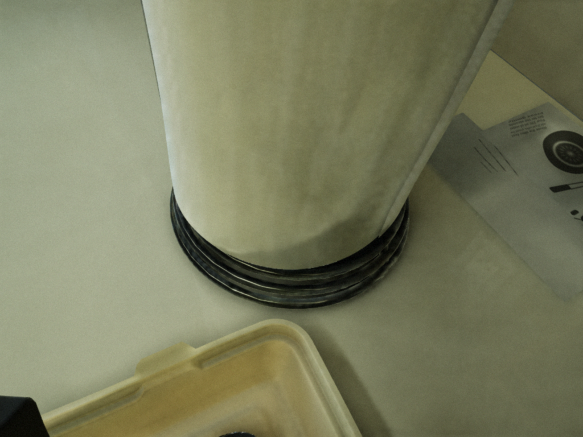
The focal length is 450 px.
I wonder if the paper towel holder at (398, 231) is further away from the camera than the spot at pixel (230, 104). Yes.
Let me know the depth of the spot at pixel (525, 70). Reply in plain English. The depth of the spot at pixel (525, 70) is 431 mm.
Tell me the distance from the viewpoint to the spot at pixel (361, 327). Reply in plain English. The spot at pixel (361, 327) lies at roughly 273 mm from the camera.
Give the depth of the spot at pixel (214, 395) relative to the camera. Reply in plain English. The spot at pixel (214, 395) has a depth from the camera of 240 mm.
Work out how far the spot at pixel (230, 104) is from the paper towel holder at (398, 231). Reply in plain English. The actual distance between the spot at pixel (230, 104) and the paper towel holder at (398, 231) is close to 169 mm.
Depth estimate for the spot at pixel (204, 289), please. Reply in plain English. From the look of it, the spot at pixel (204, 289) is 279 mm from the camera.
